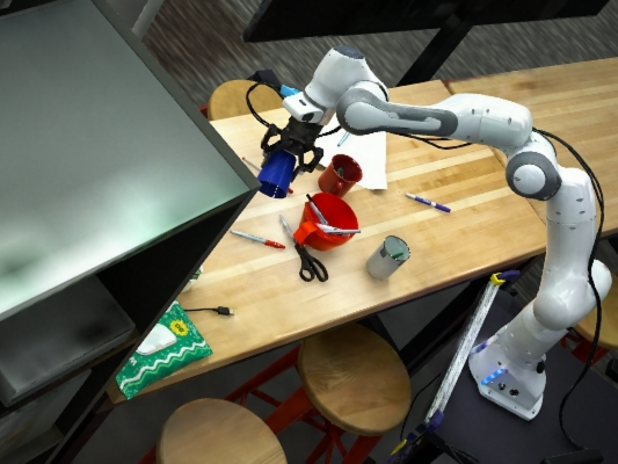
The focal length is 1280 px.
Q1. Between the stool at (372, 392) and the spot at pixel (187, 345), which is nearer the lens? Tell me briefly.
A1. The spot at pixel (187, 345) is closest.

Q2. What is the depth value of the black scissors at (306, 263) (cm)? Tell me briefly.
A2. 299 centimeters from the camera.

Q3. Give the depth of the dark red mug at (343, 183) relative to the camera. (Unit: cm) Tell me briefly.
A3. Around 313 centimeters.

Q4. From where this photo was taken, how far away is the spot at pixel (452, 108) (cm)? Tell me briefly.
A4. The camera is 276 centimeters from the spot at pixel (452, 108).

Q5. Work out how far the spot at pixel (596, 296) is from the camera's viewpoint. (Unit: cm) Tell me briefly.
A5. I'd say 289 centimeters.

Q6. what depth is the spot at pixel (347, 236) at
(Unit: cm) Tell me briefly.
A6. Its depth is about 303 centimeters.

Q7. Tell me which of the spot at pixel (365, 169) and the spot at pixel (372, 128) is more distant from the lens. Tell me briefly.
A7. The more distant is the spot at pixel (365, 169).

